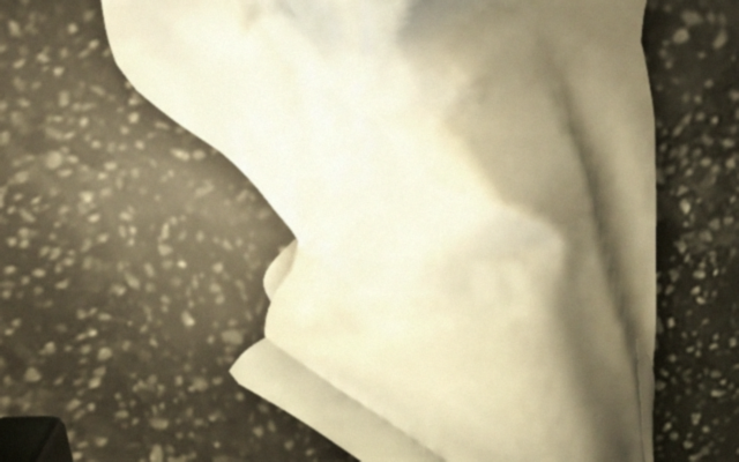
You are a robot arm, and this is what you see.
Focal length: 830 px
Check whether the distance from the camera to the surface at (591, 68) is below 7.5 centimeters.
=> no
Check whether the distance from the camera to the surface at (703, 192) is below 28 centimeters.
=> yes
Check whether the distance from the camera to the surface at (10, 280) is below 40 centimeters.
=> yes
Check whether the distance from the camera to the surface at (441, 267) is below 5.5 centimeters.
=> no
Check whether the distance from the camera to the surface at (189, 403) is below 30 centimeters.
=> yes
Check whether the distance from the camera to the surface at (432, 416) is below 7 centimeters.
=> no
